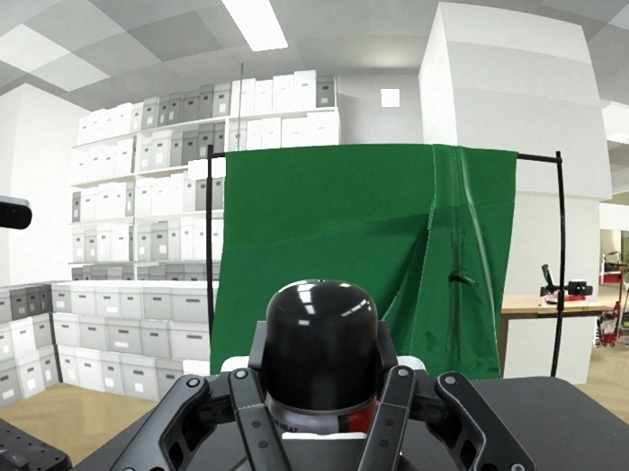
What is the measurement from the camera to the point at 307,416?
0.139 metres

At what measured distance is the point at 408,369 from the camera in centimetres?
13.4

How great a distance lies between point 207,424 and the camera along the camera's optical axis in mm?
129

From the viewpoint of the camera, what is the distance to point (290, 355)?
0.141 metres

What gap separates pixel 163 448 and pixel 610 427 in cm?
52.8

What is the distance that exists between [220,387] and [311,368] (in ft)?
0.125

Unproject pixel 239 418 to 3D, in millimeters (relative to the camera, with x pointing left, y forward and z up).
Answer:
(25, 107, -60)

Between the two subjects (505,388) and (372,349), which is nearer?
(372,349)

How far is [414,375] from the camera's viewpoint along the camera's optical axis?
13.1cm

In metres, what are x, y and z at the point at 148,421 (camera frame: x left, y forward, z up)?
(0.060, 0.107, -0.064)

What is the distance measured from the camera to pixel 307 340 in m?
0.138

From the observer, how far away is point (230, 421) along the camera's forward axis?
132mm

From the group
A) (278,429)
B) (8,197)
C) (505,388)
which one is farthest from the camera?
(505,388)

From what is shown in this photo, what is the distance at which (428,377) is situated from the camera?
13.6cm

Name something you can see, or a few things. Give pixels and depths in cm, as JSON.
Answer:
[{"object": "black can lid", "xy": [320, 371], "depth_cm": 13.7}]

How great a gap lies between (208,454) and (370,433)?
0.339 m

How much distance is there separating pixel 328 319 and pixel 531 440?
38.8cm
